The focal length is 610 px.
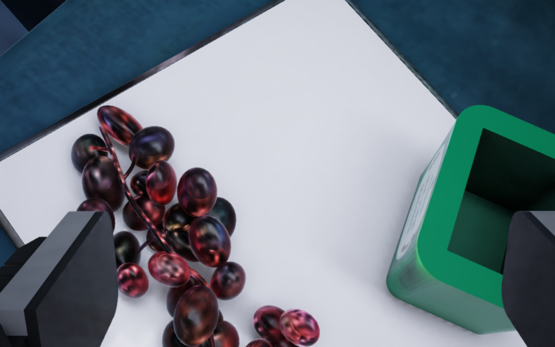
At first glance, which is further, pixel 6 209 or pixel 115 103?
pixel 115 103

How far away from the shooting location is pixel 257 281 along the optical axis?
283 mm

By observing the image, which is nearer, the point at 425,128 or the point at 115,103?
the point at 115,103

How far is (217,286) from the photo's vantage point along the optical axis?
250mm

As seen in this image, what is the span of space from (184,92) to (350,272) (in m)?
0.125

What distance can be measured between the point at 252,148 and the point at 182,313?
0.106 m

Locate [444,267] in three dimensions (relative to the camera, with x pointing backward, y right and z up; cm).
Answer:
(-23.3, 6.4, -3.6)

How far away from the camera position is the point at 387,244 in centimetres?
30.0

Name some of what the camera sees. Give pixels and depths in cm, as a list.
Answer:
- dark red grapes [202, 236]: 24.3 cm

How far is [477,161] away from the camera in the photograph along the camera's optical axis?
0.285 metres

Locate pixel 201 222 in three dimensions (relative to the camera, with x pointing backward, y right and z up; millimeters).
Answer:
(-244, -30, -20)

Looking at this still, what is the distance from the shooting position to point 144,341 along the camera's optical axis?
265 millimetres

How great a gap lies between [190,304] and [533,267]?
0.489ft

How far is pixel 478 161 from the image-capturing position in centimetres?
28.5

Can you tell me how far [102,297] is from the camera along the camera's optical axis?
0.111 m

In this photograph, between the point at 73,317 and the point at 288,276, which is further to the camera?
the point at 288,276

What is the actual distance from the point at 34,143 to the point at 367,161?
16.6cm

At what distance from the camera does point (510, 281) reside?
0.385 feet
